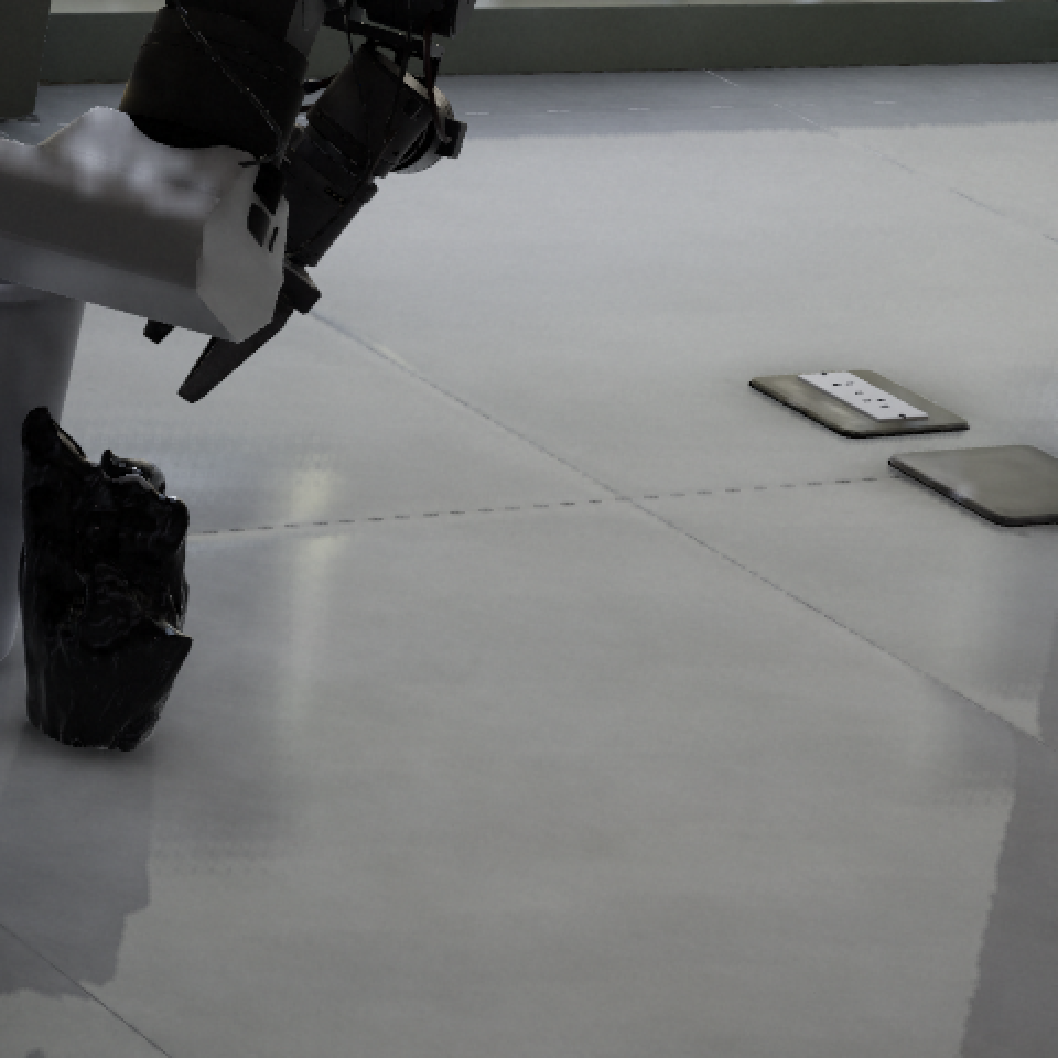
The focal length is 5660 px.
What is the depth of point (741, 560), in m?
3.680
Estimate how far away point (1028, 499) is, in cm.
388.6
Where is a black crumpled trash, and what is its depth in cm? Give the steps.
Position in the image: (126, 631)
Opposite edges: (100, 460), (110, 748)
Size in the image = √((110 - 100)² + (748 - 460)²) = 288 px
Physical size ≈ 16.5 cm
Depth = focal length × physical size / size in the image = 5660 × 16.5 / 288 = 324.3 cm
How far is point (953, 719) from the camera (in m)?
3.466
